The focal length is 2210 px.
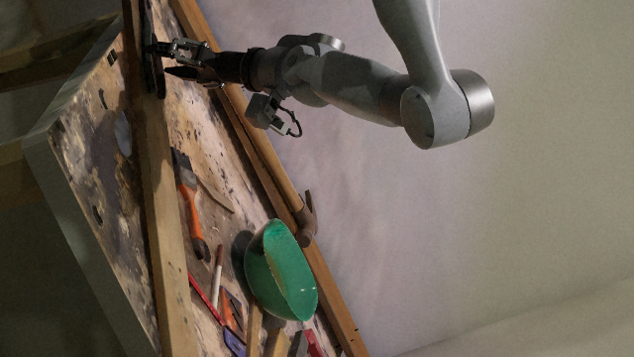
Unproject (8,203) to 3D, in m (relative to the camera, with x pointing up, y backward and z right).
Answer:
(-0.036, -3.146, -0.439)

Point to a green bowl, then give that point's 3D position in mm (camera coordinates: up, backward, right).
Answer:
(278, 292), at (-182, -3556, -61)

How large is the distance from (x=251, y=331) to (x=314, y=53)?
504 mm

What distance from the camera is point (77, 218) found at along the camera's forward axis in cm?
310.1

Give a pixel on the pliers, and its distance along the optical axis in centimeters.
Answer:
(147, 27), 346.9 centimeters

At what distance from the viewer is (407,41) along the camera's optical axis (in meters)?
2.963

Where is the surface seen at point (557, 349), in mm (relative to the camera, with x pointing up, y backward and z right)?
(-285, -3685, 400)

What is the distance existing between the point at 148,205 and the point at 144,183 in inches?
1.53

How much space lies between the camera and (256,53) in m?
3.349

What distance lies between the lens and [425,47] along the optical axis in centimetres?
295.5

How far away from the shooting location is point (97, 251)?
3.116 m

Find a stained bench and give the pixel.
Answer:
(25, 159)

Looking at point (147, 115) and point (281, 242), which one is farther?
point (281, 242)

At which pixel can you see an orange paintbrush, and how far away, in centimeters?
(181, 178), 347.1 centimeters

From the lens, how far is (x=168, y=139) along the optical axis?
344.0 centimetres

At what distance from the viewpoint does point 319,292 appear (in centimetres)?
380.6

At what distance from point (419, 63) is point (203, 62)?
0.517 meters

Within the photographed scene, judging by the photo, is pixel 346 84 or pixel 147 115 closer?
pixel 346 84

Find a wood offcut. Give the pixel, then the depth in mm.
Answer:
[275,340], 3570 mm

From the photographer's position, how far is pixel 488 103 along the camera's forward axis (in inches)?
117.50

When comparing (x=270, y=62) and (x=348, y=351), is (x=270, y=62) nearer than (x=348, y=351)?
Yes

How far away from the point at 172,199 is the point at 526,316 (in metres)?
0.798

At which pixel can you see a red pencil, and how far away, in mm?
(210, 304), 3412 mm
